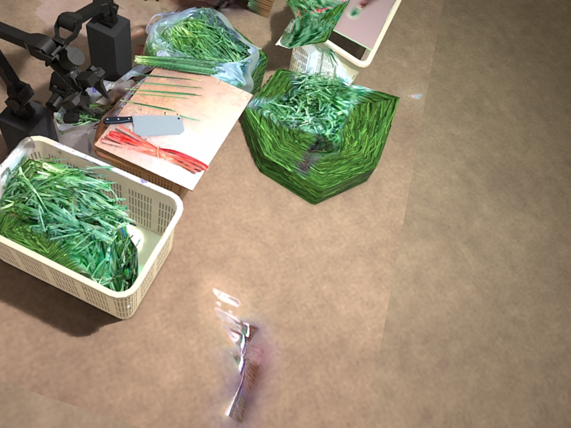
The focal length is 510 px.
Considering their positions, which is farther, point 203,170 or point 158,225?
point 158,225

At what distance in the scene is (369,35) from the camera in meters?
2.672

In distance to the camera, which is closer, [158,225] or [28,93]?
[28,93]

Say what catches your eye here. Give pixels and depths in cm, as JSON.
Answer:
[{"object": "wooden cutting board", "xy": [221, 95], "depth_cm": 228.5}, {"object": "steel cleaver", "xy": [156, 126], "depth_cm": 211.8}]

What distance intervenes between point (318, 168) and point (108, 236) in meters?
1.060

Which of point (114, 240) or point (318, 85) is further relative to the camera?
point (318, 85)

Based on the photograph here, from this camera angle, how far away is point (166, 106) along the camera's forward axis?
2.185 m

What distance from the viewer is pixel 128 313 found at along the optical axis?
205.4cm

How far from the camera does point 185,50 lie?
251.7 cm

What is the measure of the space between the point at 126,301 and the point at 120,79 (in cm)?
105.2

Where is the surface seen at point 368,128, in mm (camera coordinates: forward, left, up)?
(2715, -444, 454)

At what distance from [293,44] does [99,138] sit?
103.8 centimetres

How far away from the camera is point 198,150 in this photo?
83.36 inches

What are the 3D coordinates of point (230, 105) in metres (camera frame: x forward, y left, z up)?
(2.271, 0.242, 0.484)

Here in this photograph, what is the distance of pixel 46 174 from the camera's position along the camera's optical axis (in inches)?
77.58

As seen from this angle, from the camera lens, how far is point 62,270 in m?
1.794

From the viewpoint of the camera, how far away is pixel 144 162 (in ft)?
6.669

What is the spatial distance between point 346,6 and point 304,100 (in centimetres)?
55.8
